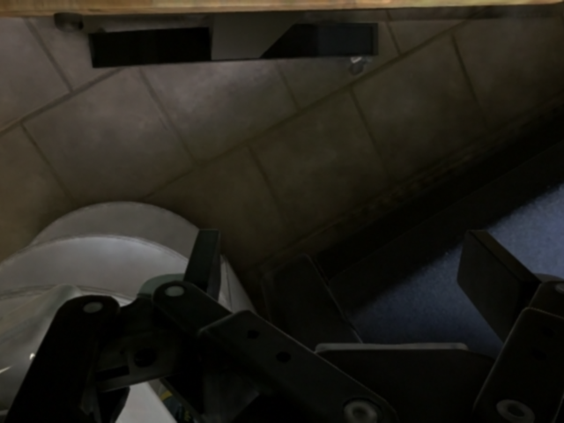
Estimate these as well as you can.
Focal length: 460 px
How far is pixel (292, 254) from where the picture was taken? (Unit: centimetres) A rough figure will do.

128 cm.

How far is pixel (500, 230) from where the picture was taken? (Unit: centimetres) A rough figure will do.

86 cm.

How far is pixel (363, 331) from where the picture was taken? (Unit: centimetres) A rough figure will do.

88 cm.

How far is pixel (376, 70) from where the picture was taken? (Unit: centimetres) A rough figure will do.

120 cm.

